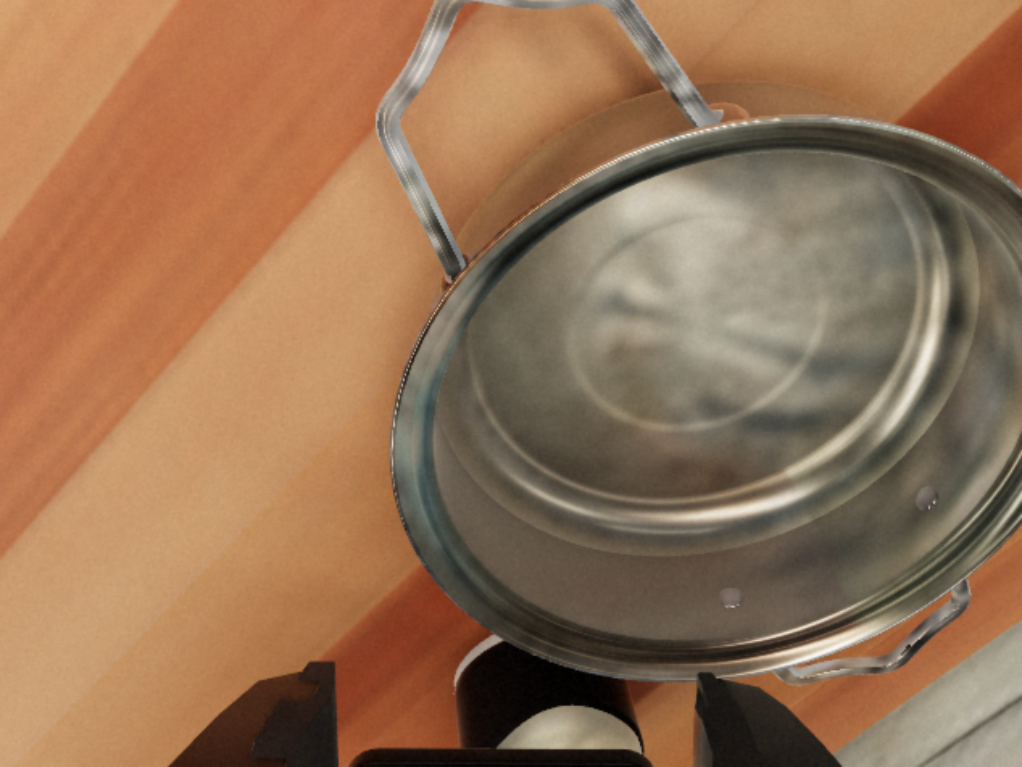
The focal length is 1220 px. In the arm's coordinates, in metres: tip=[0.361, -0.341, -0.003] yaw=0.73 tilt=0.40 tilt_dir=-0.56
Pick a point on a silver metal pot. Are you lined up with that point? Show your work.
Silver metal pot: at (824, 353)
Going straight down, the gripper lands at: (487, 523)
Gap right in the image ~ 0.055 m
Gap up in the image ~ 0.033 m
Image right, in the arm's axes = (cos(yaw), sin(yaw)) = (cos(0.73), sin(0.73)) = (0.745, 0.667)
Image up, in the arm's axes = (-sin(yaw), cos(yaw)) = (-0.667, 0.745)
Move = gap right * image right + gap up * image up = 0.055 * (0.745, 0.667) + 0.033 * (-0.667, 0.745) = (0.019, 0.061) m
Target = tip + move = (0.361, -0.341) + (0.019, 0.061) = (0.380, -0.280) m
Length of the move = sqrt(0.019**2 + 0.061**2) = 0.064 m
Lined up (within 0.02 m)? 0.064 >= 0.02, so no
